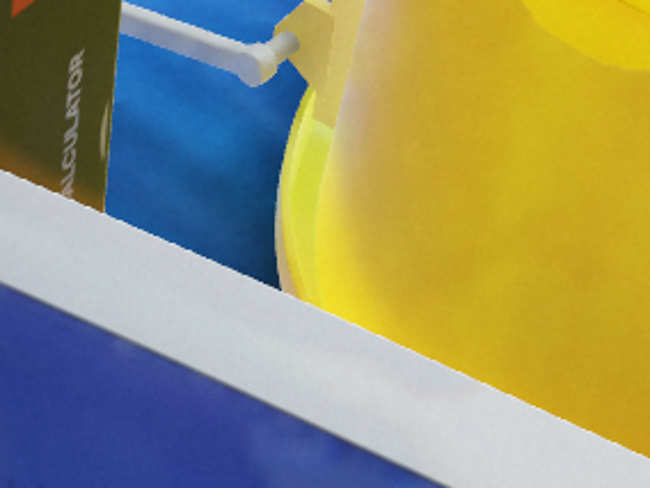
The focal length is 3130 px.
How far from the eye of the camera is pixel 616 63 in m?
0.449

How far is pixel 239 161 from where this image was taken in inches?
22.17

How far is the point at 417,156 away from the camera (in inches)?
19.27

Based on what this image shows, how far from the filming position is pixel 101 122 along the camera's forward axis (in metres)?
0.454

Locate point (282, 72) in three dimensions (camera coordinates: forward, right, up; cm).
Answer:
(58.6, -0.8, 3.2)

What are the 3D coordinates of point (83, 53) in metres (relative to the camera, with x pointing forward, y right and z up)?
(0.439, -0.034, 0.027)

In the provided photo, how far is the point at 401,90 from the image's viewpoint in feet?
1.614

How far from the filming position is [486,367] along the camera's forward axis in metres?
0.489

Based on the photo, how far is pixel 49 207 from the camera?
1.280 feet

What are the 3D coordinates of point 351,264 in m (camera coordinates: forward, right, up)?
(0.517, 0.004, -0.003)

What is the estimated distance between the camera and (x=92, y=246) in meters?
0.385

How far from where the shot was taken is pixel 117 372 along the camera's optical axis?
1.235 feet
